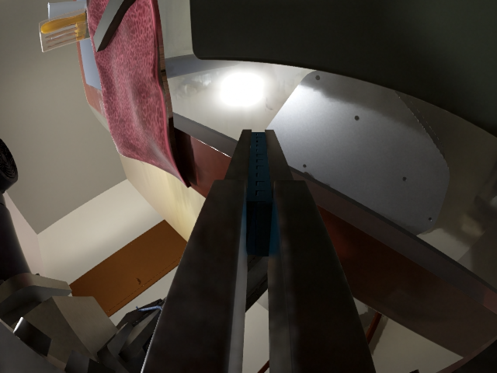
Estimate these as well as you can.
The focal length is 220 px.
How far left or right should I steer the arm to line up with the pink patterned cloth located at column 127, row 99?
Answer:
Roughly 22.1 cm to the left.
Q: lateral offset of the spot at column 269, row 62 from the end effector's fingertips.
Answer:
Looks like 0.6 cm to the right.
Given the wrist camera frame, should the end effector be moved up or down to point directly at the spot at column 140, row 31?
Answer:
It has to go up to point at the spot at column 140, row 31.
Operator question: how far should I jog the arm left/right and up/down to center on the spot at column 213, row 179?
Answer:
It needs 5.1 cm to the left and 9.6 cm down.
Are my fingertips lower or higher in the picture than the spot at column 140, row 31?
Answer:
In the picture, the fingertips appear lower than the spot at column 140, row 31.
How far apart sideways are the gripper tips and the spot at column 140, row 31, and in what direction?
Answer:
From here, 15.3 cm to the left.
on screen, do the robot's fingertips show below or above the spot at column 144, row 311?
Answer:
The robot's fingertips appear above the spot at column 144, row 311 in the picture.
